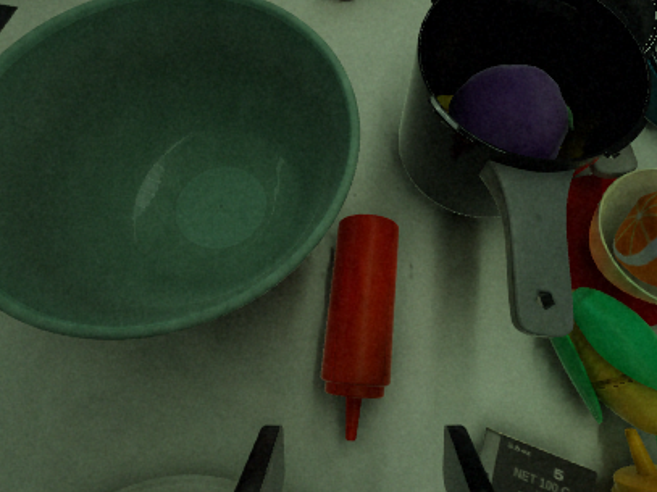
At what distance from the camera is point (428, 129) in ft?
0.557

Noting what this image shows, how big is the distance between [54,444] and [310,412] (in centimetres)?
13.3

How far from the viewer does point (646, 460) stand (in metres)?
0.156

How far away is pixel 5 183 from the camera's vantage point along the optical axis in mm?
168

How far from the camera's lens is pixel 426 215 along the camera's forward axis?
0.739 feet

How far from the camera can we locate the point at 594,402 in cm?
16.6

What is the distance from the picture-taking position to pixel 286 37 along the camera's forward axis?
0.573ft

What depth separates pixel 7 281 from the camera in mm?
142

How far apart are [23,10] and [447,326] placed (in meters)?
0.402

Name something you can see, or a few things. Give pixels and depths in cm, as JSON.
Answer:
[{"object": "toy corn cob", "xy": [622, 360], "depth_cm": 15.3}, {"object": "light green bowl", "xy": [107, 170], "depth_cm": 21.0}, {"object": "black saucepan", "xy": [604, 55], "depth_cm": 17.6}, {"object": "yellow bottle", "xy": [631, 491], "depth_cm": 15.2}, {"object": "red bottle", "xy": [354, 270], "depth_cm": 18.2}]

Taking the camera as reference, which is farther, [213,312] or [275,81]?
[275,81]

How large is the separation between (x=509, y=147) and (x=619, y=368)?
116 millimetres

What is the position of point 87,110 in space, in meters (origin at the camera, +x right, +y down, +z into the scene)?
(-0.124, -0.071, 0.196)

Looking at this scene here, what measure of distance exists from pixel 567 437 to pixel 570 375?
0.118 feet

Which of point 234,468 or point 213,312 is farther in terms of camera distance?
point 234,468

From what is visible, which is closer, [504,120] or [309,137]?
[504,120]

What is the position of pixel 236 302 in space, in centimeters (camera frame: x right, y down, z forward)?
(-3.1, 1.9, 12.5)

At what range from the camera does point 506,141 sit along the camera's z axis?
0.162m
